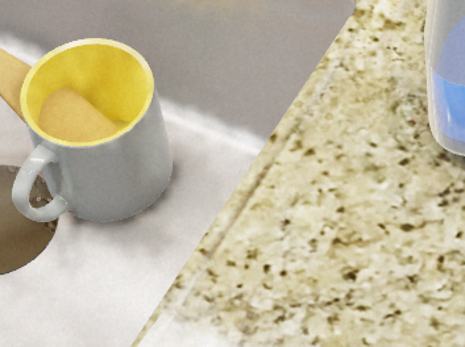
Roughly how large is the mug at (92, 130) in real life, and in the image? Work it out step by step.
Actual size ≈ 12.4 cm
Endpoints: (92, 38), (92, 220)
Apparent size = 220 − 38 = 182 px
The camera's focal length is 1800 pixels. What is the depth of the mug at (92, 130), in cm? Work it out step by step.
Distance = focal length × actual size / apparent size = 1800 × 12.4 / 182 = 122.6 cm
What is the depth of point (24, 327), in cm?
118.2
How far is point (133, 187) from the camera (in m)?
1.201
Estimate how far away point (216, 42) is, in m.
1.209
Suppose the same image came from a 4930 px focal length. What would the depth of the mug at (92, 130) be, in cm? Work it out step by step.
Distance = focal length × actual size / apparent size = 4930 × 12.4 / 182 = 335.9 cm
